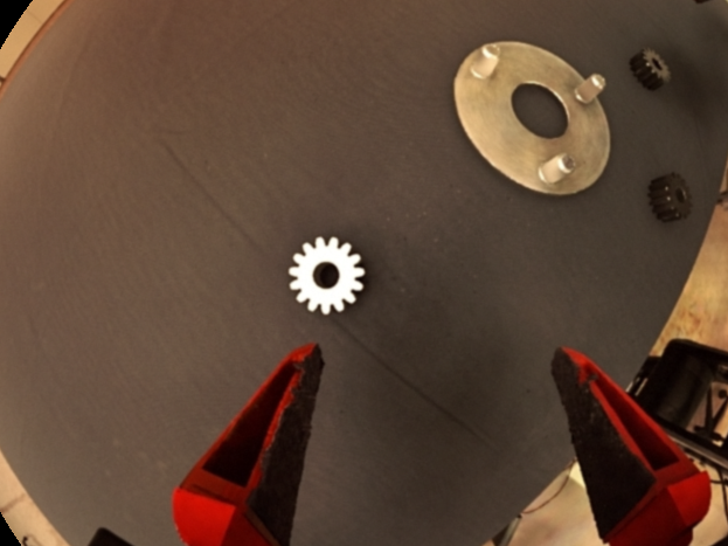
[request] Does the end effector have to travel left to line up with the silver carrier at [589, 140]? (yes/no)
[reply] no
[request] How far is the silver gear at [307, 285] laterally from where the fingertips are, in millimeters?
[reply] left: 68 mm
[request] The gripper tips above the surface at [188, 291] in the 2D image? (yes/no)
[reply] no
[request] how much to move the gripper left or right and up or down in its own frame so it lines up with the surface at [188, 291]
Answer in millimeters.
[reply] left: 164 mm / down: 16 mm
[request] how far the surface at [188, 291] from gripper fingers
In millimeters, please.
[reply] about 184 mm
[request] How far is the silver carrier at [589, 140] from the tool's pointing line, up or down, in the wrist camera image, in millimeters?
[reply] up: 83 mm
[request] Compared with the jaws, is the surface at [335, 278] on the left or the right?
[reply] left
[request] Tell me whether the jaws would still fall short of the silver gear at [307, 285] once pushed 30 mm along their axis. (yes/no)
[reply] yes
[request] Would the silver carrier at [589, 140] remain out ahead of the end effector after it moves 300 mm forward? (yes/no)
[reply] no
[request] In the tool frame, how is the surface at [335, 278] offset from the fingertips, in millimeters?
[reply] left: 59 mm / down: 12 mm / forward: 97 mm
